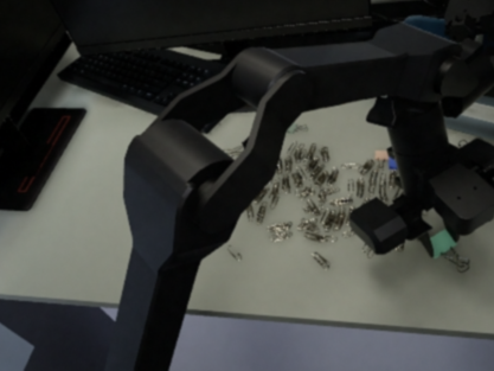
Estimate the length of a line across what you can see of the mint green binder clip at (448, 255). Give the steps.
Physical size ≈ 5.1 cm
Opposite edges: (434, 235), (461, 272)
Size in pixels = sqrt((461 - 434)^2 + (272 - 235)^2) = 46 px
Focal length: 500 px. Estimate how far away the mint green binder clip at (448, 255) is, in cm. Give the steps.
Distance = focal length * physical size / size in pixels = 500 * 5.1 / 46 = 55.4 cm
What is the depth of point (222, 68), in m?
0.920
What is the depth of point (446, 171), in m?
0.507
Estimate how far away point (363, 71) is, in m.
0.377
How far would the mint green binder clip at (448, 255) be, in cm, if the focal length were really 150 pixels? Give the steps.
Distance = focal length * physical size / size in pixels = 150 * 5.1 / 46 = 16.6 cm
